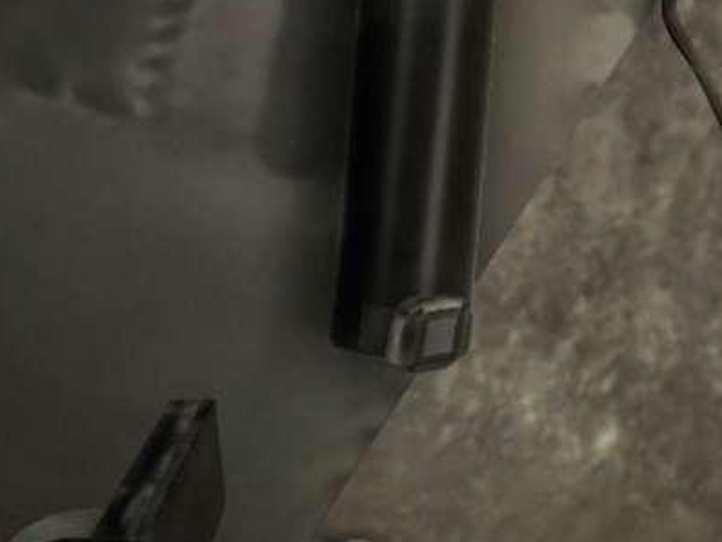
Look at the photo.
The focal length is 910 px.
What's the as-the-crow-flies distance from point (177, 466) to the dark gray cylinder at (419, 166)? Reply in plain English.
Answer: Taking depth into account, point (177, 466) and the dark gray cylinder at (419, 166) are 12.8 cm apart.
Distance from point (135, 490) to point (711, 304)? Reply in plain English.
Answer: The distance from point (711, 304) to point (135, 490) is 115.7 cm.
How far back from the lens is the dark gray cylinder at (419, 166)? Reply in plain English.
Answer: The distance between the lens and the dark gray cylinder at (419, 166) is 23.8 cm.
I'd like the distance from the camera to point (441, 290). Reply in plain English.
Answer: The estimated depth of point (441, 290) from the camera is 24.1 cm.
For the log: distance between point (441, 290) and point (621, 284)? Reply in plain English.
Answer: Straight-line distance, point (441, 290) to point (621, 284): 95.8 cm.
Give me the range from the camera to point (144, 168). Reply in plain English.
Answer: Seen from the camera, point (144, 168) lies at a depth of 26.5 cm.
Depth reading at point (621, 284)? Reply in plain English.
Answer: The estimated depth of point (621, 284) from the camera is 114.6 cm.
